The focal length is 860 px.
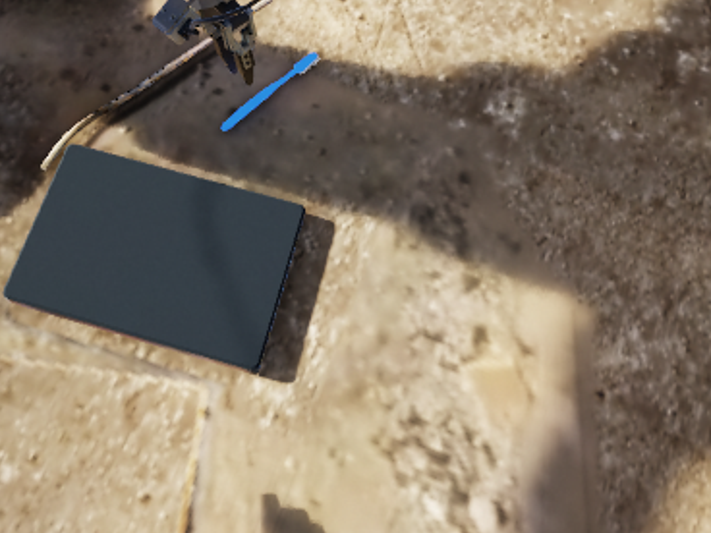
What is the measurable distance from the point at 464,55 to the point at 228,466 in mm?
626

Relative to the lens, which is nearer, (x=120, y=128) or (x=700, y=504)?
(x=700, y=504)

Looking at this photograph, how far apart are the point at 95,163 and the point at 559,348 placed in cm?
60.0

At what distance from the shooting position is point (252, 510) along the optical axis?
945 millimetres

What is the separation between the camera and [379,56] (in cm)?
116.3

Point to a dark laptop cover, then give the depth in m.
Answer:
[118,219], 1.011 m

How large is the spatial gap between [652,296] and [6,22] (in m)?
0.915

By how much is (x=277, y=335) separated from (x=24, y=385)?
0.967 feet

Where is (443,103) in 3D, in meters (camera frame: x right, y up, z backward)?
(0.116, 0.219, -1.147)

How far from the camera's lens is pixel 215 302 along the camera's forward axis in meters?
0.990

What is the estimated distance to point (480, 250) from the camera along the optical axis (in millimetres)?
1080

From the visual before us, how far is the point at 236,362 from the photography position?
96.9cm

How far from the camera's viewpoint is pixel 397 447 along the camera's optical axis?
987 millimetres

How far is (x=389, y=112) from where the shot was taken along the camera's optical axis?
44.62 inches

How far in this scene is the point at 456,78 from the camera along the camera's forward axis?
45.80 inches

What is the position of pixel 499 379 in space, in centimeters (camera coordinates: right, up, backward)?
(16.1, -12.6, -102.7)

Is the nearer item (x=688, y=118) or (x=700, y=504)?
(x=700, y=504)
